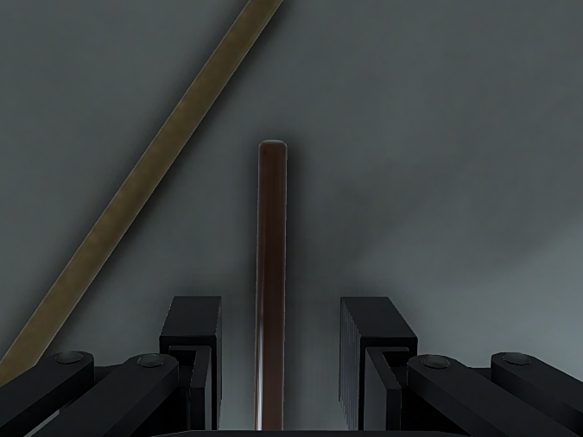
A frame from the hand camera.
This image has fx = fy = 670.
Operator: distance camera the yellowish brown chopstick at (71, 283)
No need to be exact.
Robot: 0.11m
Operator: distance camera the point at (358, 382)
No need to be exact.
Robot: 0.10m
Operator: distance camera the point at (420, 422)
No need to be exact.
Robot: 0.09m
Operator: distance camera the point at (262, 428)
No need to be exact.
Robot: 0.12m
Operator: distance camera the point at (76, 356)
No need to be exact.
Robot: 0.08m
